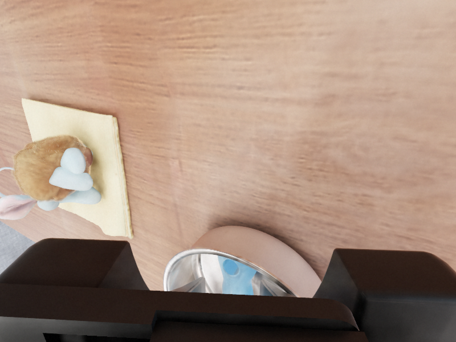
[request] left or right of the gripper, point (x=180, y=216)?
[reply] Left.
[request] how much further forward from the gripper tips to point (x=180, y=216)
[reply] 3.1 cm.
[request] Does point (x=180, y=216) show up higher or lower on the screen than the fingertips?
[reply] Higher.
